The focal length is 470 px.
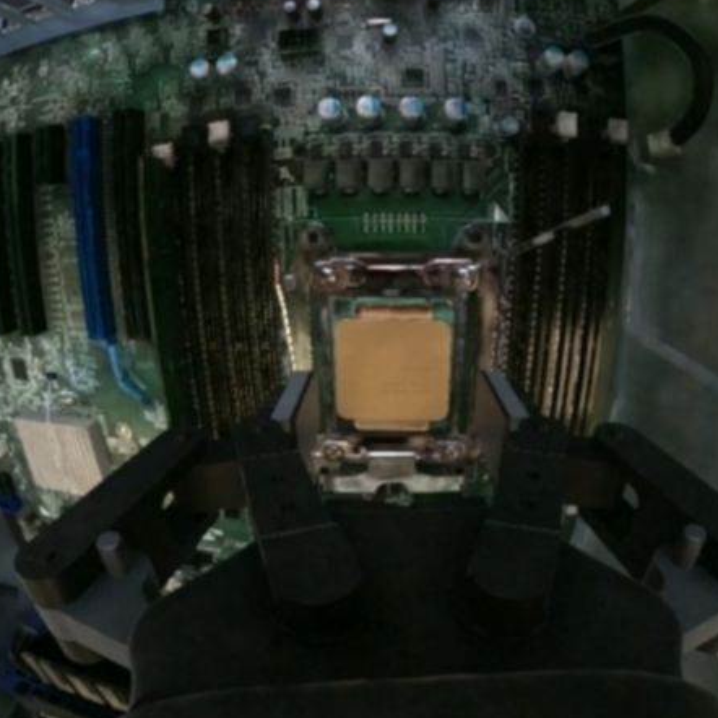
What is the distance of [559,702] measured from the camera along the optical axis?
2.3 centimetres

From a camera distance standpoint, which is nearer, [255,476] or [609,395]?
[255,476]

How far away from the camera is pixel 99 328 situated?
0.170m

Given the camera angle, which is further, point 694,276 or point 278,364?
point 278,364

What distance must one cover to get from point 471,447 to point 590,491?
8.6cm

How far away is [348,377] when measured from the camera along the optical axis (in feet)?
0.575

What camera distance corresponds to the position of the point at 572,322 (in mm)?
166

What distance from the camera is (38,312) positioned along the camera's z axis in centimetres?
17.6

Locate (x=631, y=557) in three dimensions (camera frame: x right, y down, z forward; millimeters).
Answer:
(60, 46, 87)

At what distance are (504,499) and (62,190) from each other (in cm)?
19.7

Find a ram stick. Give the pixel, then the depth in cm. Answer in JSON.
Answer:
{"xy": [158, 203], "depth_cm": 14.2}

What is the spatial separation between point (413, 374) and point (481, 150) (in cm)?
8.6

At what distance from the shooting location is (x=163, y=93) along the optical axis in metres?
0.148

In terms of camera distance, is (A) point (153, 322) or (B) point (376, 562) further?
(A) point (153, 322)

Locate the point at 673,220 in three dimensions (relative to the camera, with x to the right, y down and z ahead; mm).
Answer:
(102, -43, 124)

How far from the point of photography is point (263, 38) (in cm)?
14.0

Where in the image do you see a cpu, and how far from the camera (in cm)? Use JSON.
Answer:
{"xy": [406, 340], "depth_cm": 16.9}

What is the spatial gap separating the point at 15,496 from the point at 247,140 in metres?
0.243

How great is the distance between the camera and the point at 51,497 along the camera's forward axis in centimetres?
22.0
